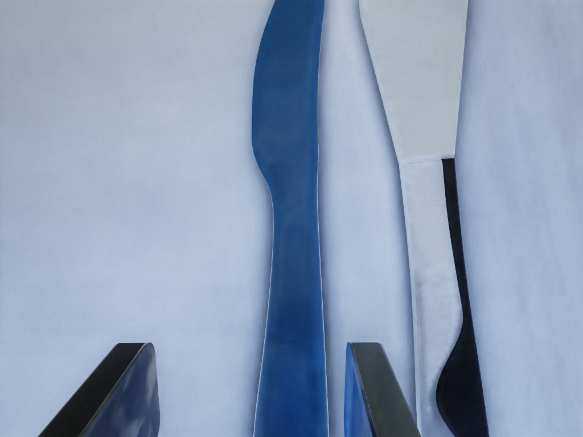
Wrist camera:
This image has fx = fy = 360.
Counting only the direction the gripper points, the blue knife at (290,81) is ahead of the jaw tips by 6 centimeters.
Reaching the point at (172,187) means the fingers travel 3 centimeters left, 3 centimeters up and 5 centimeters forward.
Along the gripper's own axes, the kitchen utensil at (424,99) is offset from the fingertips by 5 centimeters right, 6 centimeters up and 5 centimeters forward.
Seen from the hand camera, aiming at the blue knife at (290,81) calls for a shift up.
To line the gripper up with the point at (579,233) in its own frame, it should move 9 centimeters right and 2 centimeters up.
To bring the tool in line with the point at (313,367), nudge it right.
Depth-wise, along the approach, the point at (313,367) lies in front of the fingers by 3 centimeters.
